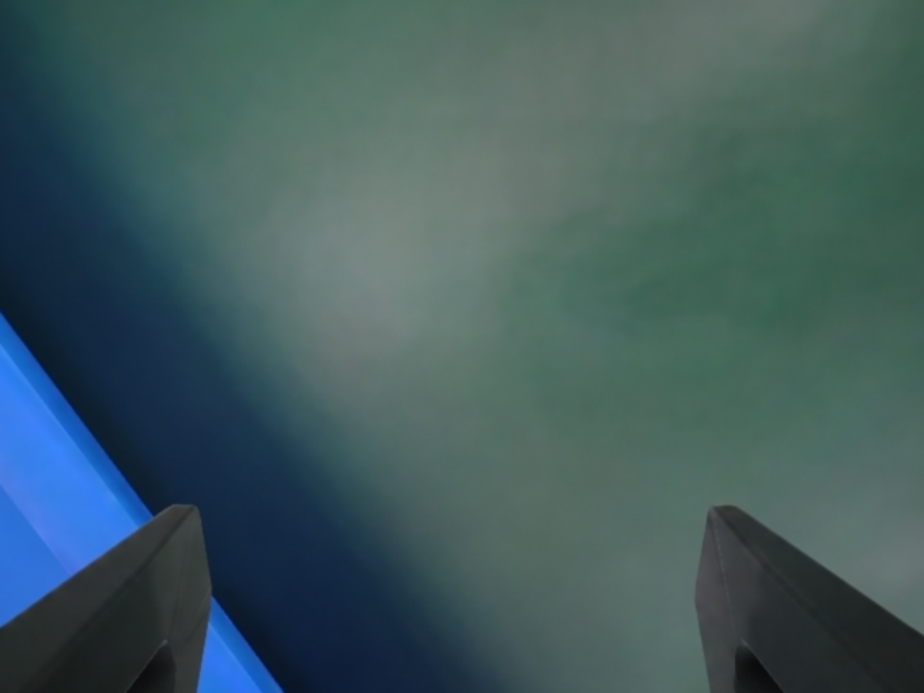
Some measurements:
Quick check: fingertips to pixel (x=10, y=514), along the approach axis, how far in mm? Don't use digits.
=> seventy-eight millimetres
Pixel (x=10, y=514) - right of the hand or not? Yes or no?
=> no
